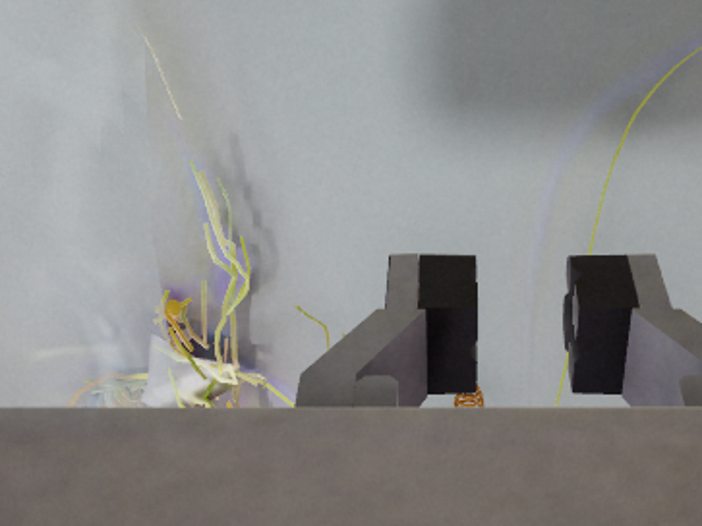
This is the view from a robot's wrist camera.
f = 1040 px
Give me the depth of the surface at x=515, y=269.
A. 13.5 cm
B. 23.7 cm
B.
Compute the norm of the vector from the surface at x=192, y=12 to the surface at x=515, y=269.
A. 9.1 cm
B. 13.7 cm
A.
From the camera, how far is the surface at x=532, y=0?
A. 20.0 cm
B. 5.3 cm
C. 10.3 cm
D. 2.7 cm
A.
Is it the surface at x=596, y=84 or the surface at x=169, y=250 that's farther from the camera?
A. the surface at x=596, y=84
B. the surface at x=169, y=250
B.
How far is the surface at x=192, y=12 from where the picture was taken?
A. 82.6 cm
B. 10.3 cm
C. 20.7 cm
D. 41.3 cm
C.
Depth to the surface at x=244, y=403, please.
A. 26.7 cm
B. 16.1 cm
A.
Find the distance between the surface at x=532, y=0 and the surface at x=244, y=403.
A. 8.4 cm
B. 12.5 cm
B.
